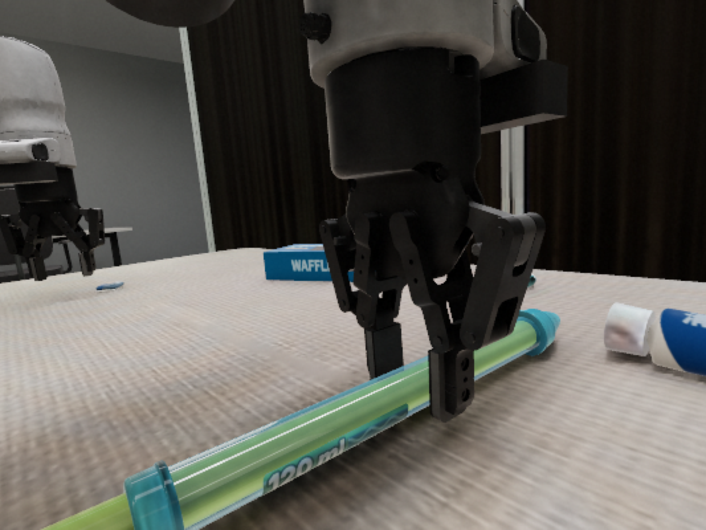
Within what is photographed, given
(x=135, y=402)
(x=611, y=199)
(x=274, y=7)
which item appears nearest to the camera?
(x=135, y=402)

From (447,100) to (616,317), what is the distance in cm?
20.2

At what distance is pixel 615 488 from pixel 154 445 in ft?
0.71

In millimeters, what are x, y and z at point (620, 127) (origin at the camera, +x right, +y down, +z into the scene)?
(603, -310, 902)

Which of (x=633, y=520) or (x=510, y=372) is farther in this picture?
(x=510, y=372)

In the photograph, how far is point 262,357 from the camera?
323mm

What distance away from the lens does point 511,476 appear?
17.0cm

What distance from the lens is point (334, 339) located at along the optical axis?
1.154 ft

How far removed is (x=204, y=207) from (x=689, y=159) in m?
1.38

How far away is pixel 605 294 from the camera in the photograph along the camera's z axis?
0.43m

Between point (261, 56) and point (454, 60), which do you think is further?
point (261, 56)

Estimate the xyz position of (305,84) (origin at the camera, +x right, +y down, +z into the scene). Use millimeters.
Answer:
(-166, -628, 1374)

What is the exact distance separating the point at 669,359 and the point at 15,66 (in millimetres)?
786

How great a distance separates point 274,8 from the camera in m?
1.33

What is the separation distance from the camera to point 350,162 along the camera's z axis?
17.9cm

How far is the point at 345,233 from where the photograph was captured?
0.25 m

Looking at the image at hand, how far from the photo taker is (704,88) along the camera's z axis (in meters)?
0.83
